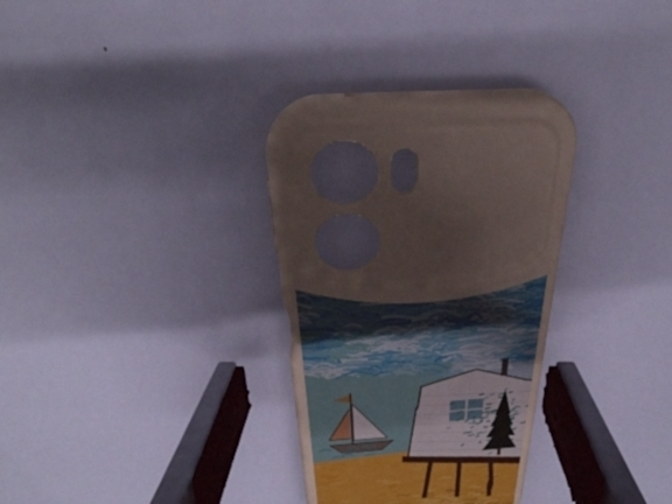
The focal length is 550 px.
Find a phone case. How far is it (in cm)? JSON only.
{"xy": [390, 425], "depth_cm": 18.1}
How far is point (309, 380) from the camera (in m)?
0.169
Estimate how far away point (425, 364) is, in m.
0.171
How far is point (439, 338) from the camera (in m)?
0.167
